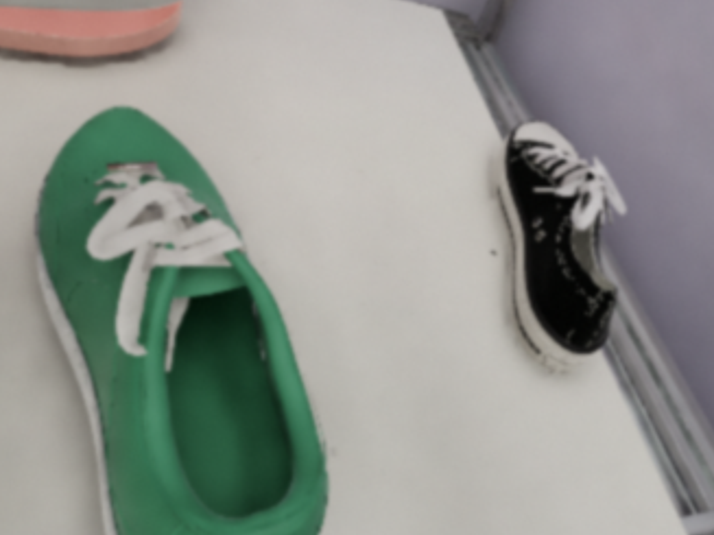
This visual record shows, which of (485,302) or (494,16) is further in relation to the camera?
(494,16)

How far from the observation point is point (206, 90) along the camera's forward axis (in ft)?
1.493

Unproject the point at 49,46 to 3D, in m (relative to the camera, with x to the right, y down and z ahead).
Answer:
(-0.213, -0.157, 0.412)

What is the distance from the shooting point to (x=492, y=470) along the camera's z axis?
31.5 cm

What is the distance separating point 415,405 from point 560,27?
52.4 cm

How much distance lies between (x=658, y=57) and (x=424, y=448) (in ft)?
1.397

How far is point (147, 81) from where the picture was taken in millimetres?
442

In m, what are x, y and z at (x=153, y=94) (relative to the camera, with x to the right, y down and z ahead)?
(-0.150, -0.132, 0.434)

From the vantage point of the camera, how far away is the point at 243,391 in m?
0.276

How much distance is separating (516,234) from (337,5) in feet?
1.184

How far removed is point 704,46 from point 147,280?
1.573 ft

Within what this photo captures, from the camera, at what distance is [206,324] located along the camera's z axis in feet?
0.974

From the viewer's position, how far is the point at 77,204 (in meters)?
0.279

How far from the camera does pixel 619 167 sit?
535 millimetres

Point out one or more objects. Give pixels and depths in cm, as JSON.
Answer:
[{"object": "green shoe", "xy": [119, 239], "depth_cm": 21.9}, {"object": "black shoe", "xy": [564, 313], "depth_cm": 33.6}]

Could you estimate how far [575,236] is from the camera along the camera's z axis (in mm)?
441

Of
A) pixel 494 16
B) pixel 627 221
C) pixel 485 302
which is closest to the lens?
pixel 485 302
